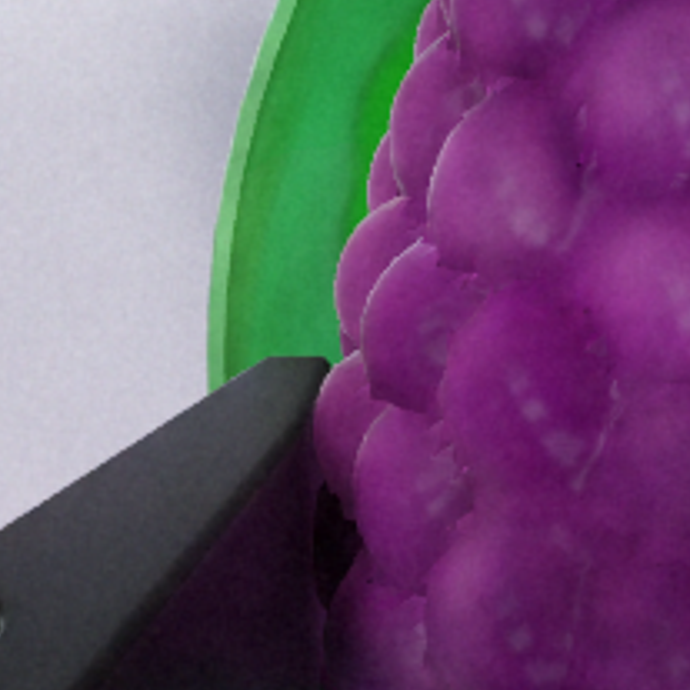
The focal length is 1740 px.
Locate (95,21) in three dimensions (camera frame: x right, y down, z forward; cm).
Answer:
(-2.9, -3.8, 20.6)

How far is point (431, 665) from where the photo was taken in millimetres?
90

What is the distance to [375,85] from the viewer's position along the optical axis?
7.25 inches

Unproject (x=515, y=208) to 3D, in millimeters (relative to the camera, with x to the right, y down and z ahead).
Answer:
(8, -7, 86)

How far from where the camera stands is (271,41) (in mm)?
138

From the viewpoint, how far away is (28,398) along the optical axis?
0.710 feet

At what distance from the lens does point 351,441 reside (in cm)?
9.5

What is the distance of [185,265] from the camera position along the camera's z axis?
0.701 ft

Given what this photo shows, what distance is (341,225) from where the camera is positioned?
0.610 ft

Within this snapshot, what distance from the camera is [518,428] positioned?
0.08m

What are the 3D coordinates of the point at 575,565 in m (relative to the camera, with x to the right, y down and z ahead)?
(0.011, 0.011, 0.084)

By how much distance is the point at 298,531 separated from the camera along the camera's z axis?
96 mm
